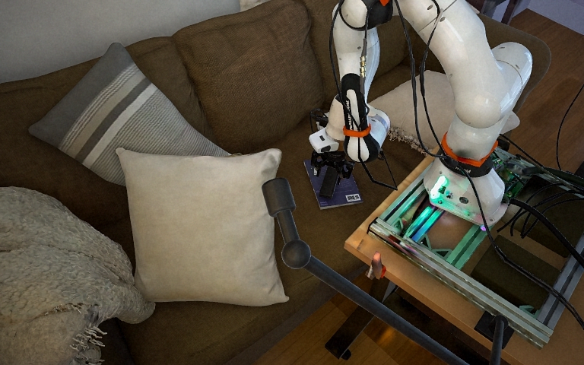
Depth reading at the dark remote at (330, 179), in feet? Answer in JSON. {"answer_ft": 5}
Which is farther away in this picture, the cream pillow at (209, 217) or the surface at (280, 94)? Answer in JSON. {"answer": "surface at (280, 94)"}
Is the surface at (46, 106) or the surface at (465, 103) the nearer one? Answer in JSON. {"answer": "surface at (465, 103)"}
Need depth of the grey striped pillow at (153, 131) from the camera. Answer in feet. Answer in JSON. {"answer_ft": 4}
